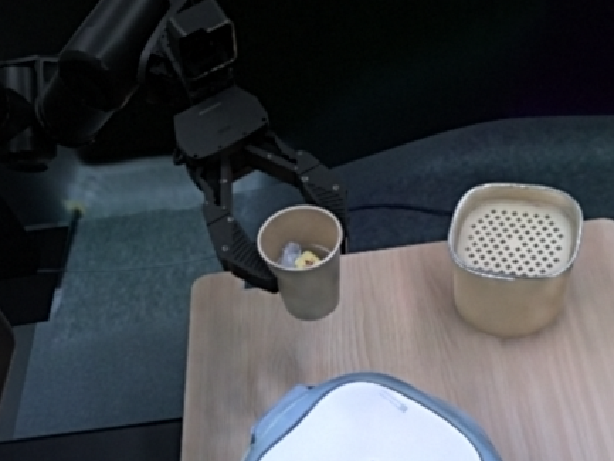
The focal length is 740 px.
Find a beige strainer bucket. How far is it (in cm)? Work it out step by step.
Pixel: (514, 314)
Endpoints: (454, 280), (562, 307)
Size in pixels = √((562 - 454)² + (307 - 280)²) = 111 px
Real size ≈ 13.9 cm
Depth = focal length × real size / size in pixels = 740 × 13.9 / 111 = 92.7 cm
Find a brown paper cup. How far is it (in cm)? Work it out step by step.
Pixel: (311, 301)
Endpoints: (299, 206), (299, 319)
Size in pixels = 319 - 206 = 113 px
Real size ≈ 9.8 cm
Depth = focal length × real size / size in pixels = 740 × 9.8 / 113 = 64.2 cm
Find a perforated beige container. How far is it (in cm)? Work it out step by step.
Pixel: (519, 203)
Endpoints: (452, 223), (581, 237)
Size in pixels = √((581 - 452)² + (237 - 223)²) = 130 px
Real size ≈ 14.5 cm
Depth = focal length × real size / size in pixels = 740 × 14.5 / 130 = 82.5 cm
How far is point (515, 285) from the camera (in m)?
0.837
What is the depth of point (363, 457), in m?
0.595
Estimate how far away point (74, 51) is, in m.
0.707
